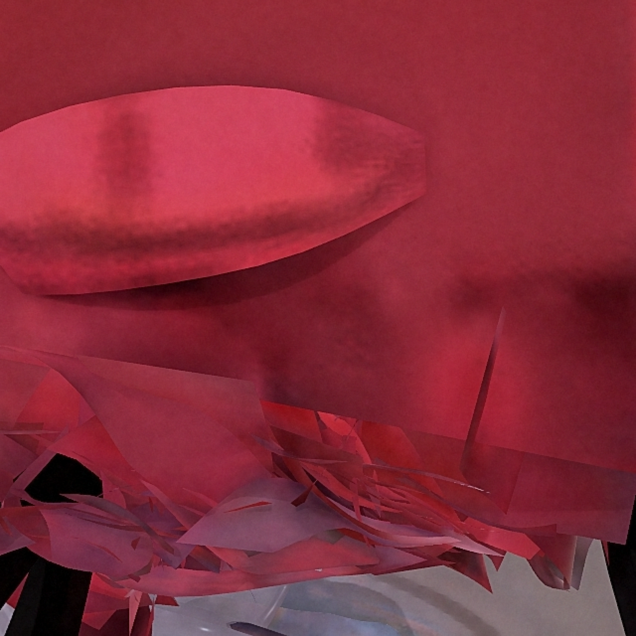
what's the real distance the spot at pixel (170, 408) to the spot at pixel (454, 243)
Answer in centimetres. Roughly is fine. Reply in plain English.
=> The distance separating the spot at pixel (170, 408) and the spot at pixel (454, 243) is roughly 4 cm.
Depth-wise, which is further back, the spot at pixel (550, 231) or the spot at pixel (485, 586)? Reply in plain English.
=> In terms of distance to the camera, between the spot at pixel (550, 231) and the spot at pixel (485, 586) the larger belongs to the spot at pixel (485, 586).
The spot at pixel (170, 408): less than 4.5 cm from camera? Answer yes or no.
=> no
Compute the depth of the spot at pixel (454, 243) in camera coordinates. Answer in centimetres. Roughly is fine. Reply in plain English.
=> The camera sees the spot at pixel (454, 243) at a depth of 8 cm.
